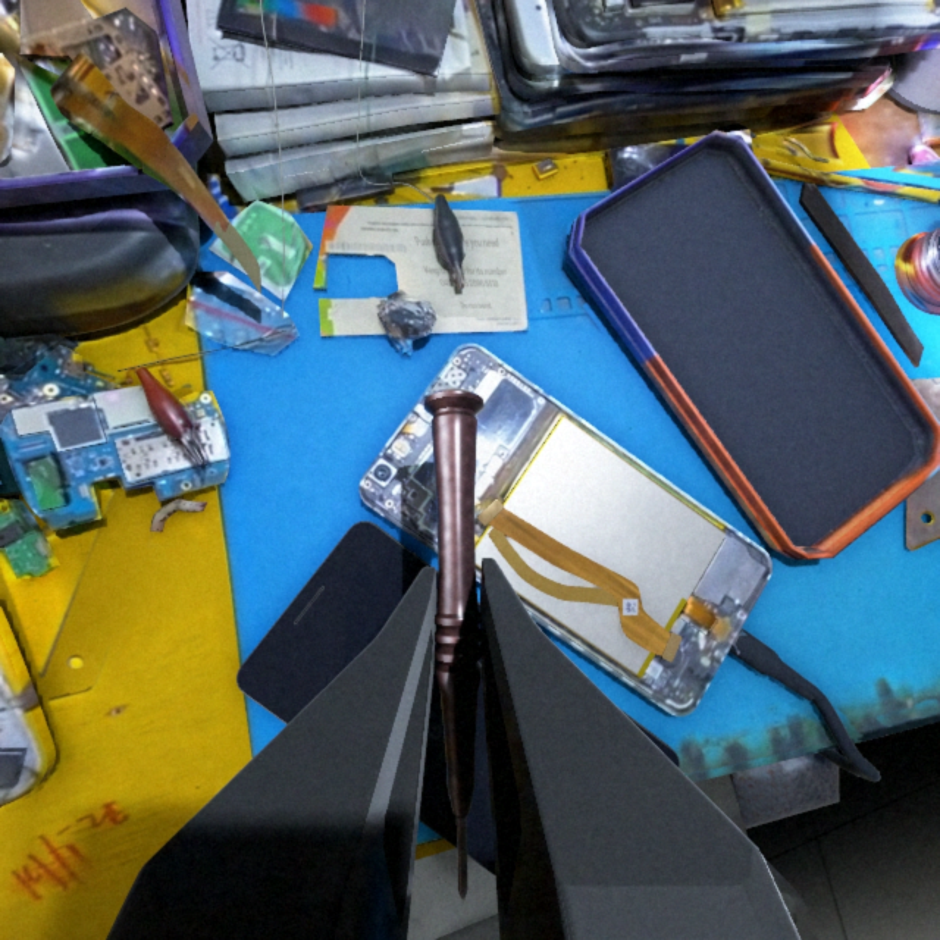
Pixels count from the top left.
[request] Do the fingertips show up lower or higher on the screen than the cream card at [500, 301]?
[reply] Lower.
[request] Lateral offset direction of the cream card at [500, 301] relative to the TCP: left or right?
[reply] Right.
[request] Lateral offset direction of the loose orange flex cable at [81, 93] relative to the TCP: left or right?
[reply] Left.
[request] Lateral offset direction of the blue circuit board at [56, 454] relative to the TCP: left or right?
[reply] Left.
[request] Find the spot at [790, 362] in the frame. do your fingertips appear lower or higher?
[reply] Lower.
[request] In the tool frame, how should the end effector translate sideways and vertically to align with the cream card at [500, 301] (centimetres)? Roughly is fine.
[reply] Right 2 centimetres, then up 5 centimetres.
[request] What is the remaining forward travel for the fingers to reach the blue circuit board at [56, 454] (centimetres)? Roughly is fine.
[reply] 5 centimetres.
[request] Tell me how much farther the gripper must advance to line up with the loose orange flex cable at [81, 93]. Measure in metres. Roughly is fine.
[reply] 0.08 metres.
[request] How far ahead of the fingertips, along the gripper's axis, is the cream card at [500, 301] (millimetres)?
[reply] 110 millimetres.
